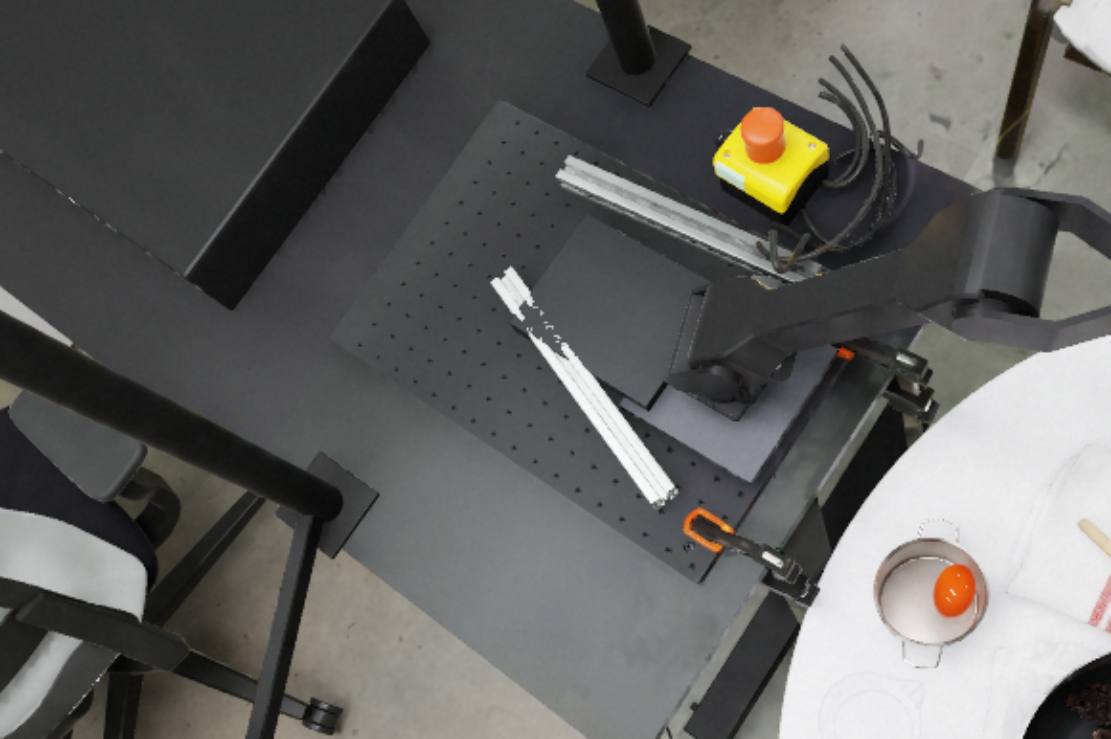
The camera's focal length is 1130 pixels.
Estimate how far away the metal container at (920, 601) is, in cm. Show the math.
True span ≈ 9.8 cm
Edges: (889, 633), (970, 552)
Span in the image = √((970 − 889)² + (633 − 552)²) = 115 px
Distance = focal length × true span ÷ span in the image = 1130 × 9.8 ÷ 115 = 96.3 cm
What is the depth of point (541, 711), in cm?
179.8
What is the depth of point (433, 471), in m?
1.075
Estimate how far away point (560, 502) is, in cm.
103.3
